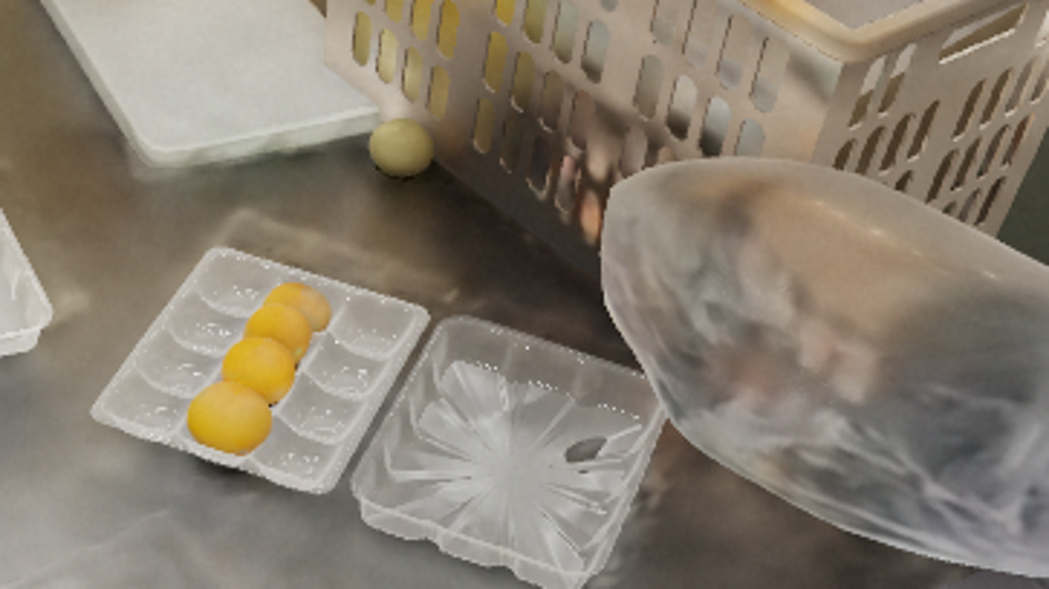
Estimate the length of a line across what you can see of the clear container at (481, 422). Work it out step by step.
Real span ≈ 16.7 cm
Opposite edges: (390, 408), (635, 494)
Span in the image = √((635 − 390)² + (494 − 408)²) = 260 px
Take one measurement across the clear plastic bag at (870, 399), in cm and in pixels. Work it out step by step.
Real span ≈ 19.1 cm
Opposite edges: (814, 513), (959, 219)
Span in the image = √((959 − 814)² + (513 − 219)²) = 328 px
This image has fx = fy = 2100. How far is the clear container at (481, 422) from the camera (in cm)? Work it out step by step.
Distance = focal length × real span ÷ span in the image = 2100 × 16.7 ÷ 260 = 134.9 cm
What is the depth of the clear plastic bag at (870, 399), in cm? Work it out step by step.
Distance = focal length × real span ÷ span in the image = 2100 × 19.1 ÷ 328 = 122.3 cm
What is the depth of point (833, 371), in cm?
120.3
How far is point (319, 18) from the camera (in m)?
1.712
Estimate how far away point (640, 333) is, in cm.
127.8
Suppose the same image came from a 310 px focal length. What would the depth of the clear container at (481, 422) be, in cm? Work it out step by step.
Distance = focal length × real span ÷ span in the image = 310 × 16.7 ÷ 260 = 19.9 cm
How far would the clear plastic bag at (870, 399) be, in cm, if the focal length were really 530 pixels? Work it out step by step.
Distance = focal length × real span ÷ span in the image = 530 × 19.1 ÷ 328 = 30.9 cm
